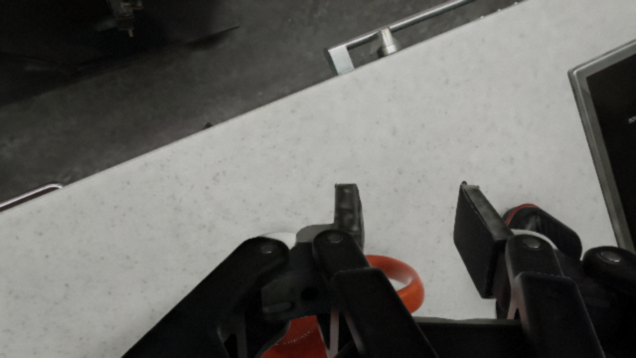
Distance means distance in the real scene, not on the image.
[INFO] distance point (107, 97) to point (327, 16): 599 mm
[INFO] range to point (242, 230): 305 mm
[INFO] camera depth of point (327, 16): 1215 mm
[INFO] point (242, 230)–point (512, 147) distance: 226 mm
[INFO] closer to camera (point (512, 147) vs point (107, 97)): Point (512, 147)
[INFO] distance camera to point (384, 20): 1265 mm
